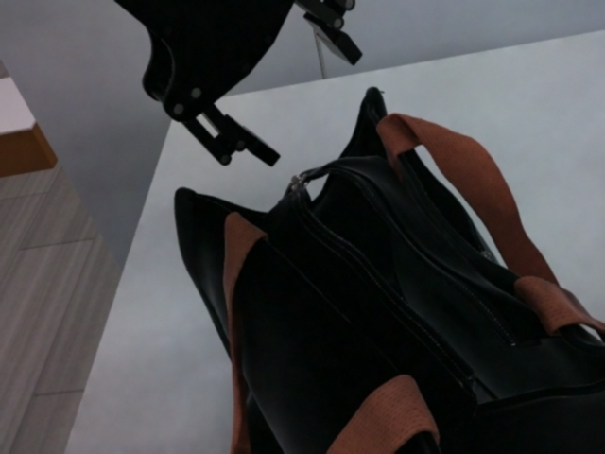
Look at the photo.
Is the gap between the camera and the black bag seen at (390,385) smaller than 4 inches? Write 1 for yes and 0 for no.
0
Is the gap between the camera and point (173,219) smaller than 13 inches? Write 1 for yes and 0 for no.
0
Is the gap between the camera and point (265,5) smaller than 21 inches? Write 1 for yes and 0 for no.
1
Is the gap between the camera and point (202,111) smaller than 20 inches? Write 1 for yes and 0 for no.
1
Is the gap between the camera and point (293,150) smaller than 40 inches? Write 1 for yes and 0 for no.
1
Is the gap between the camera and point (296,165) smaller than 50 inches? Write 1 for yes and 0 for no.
1
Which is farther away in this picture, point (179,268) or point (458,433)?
Point (179,268)
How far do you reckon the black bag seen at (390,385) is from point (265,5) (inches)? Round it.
6 inches
